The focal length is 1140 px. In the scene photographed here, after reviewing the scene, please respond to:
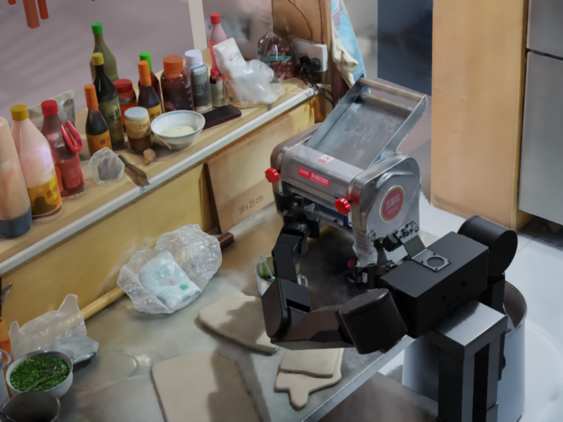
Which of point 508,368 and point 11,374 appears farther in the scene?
point 508,368

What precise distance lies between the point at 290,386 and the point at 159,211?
2.457 ft

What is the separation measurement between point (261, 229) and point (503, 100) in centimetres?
144.3

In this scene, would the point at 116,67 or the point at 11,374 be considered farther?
the point at 116,67

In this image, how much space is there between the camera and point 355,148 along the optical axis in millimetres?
3318

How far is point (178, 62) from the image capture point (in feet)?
11.437

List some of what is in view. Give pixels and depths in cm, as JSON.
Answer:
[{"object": "orange-capped bottle", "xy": [183, 96], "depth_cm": 353.1}, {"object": "clear plastic bag", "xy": [195, 256], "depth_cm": 336.9}]

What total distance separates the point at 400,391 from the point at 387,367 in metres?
0.399

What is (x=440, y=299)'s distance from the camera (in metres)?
2.562

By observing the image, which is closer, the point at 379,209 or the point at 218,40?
the point at 379,209

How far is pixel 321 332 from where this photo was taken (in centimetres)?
262.9

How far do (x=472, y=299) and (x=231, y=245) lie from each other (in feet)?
3.500

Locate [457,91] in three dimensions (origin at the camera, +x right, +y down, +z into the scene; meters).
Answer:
(0.724, -0.493, 4.706)

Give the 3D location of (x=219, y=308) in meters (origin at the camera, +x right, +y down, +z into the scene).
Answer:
(-0.177, 0.276, 3.233)

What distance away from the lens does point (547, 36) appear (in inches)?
169.03

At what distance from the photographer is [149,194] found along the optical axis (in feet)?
10.997

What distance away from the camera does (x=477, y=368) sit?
2.682 meters

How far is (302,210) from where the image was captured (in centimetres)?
308.7
